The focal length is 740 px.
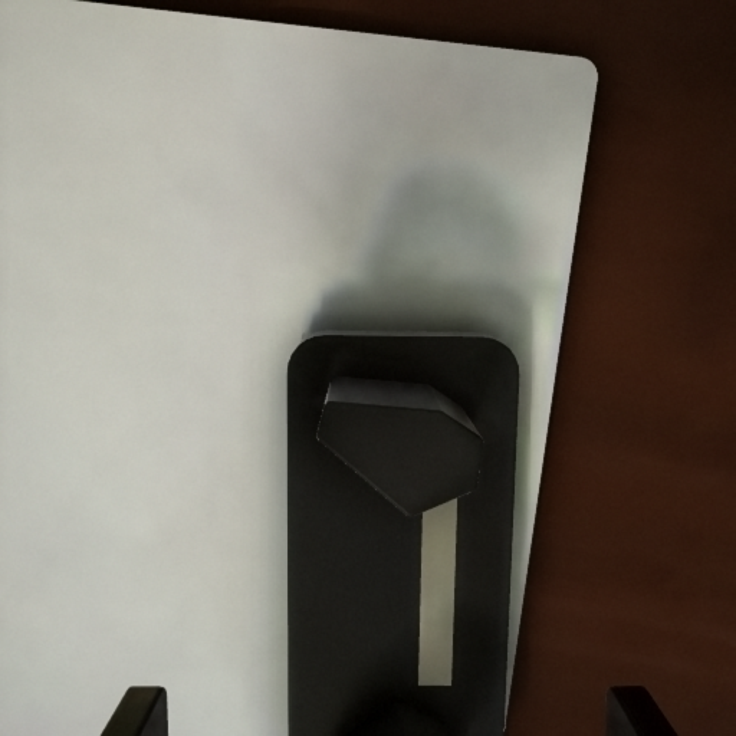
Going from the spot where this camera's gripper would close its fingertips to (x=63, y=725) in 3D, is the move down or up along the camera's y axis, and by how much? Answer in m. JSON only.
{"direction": "down", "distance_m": 0.038}

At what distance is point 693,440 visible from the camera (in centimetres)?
21.8

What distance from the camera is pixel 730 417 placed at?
0.711ft

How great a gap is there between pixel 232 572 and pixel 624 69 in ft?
0.587

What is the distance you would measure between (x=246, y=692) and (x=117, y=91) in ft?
0.570

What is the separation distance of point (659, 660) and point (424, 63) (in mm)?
188

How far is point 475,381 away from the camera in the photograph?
19.2 centimetres

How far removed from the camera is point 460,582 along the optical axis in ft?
0.658

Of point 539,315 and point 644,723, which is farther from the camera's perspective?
point 539,315

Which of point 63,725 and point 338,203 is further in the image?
point 63,725

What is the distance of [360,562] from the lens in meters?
0.199

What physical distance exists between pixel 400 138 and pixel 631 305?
0.081 meters

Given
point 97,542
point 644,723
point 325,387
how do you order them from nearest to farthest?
point 644,723, point 325,387, point 97,542

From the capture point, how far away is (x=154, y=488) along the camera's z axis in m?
0.211

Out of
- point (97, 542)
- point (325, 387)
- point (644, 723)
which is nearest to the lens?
point (644, 723)

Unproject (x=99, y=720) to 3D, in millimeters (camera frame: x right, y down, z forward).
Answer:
(-80, 105, 221)

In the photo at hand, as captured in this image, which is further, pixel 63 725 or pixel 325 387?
pixel 63 725

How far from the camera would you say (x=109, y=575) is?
0.703 feet

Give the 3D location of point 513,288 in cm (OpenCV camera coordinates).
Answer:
(4.0, -2.2, 20.3)

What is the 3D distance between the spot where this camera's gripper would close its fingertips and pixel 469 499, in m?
0.057

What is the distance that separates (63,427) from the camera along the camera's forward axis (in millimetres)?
208

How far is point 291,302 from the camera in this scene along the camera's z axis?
20.3 cm

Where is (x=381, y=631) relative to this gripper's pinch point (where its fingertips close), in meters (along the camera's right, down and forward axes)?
(0.000, 0.004, 0.044)

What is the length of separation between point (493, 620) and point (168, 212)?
0.465 feet

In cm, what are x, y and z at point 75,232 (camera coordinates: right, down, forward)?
(-7.9, -3.7, 20.0)

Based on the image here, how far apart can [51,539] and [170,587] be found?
0.037 meters

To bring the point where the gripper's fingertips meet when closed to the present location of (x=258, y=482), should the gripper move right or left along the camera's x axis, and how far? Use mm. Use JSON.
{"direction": "left", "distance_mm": 35}
